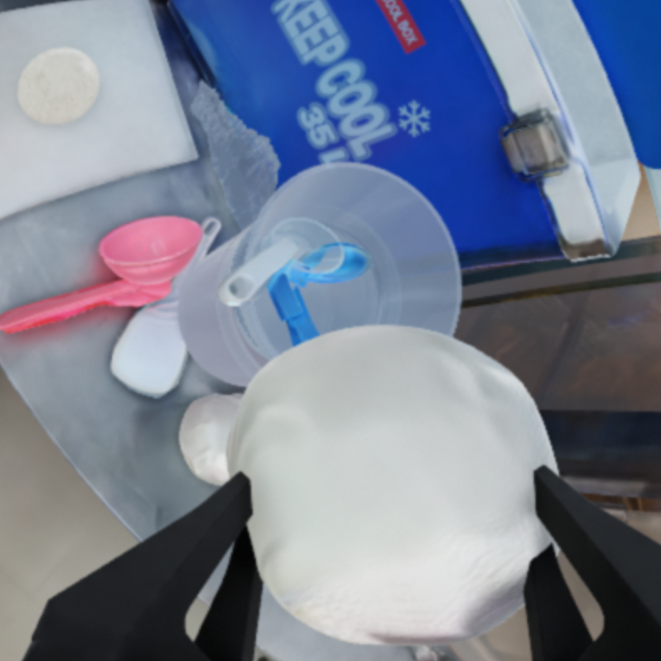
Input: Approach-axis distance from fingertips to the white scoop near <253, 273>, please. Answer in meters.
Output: 0.151 m.
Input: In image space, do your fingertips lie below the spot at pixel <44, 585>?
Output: No.
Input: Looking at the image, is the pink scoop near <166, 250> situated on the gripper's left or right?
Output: Left.
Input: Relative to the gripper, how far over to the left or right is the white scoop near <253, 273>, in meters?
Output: 0.080 m left.
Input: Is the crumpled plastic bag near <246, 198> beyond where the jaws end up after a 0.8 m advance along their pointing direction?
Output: No.
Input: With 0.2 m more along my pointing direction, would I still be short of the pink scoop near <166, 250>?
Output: Yes.
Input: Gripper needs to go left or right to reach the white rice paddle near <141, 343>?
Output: Left.
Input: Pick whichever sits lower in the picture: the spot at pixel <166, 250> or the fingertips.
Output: The fingertips.
